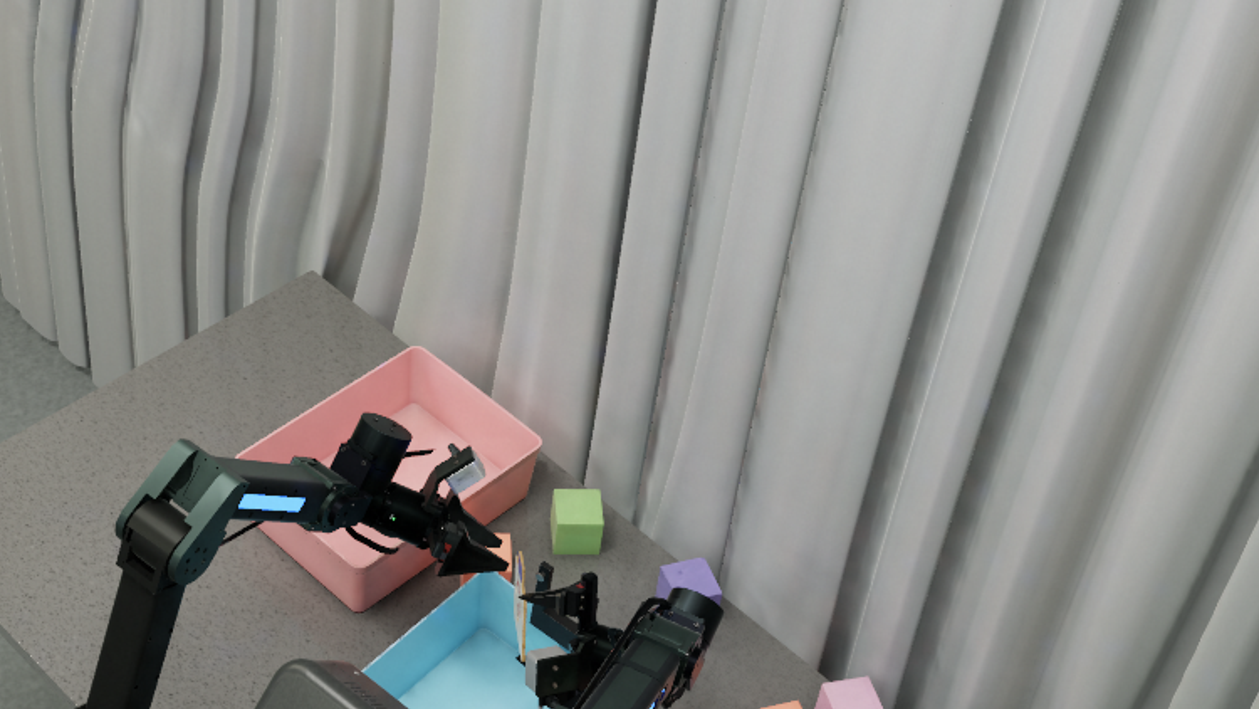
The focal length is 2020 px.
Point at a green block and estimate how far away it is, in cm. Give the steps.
Position in the image: (573, 528)
Edges: (577, 489), (577, 554)
Apparent size = 554 - 489 = 65 px
Physical size: about 8.4 cm
Depth = focal length * physical size / apparent size = 2020 * 8.4 / 65 = 261.0 cm
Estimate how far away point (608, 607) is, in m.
2.578
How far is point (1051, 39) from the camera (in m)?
1.827
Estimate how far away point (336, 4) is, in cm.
268.3
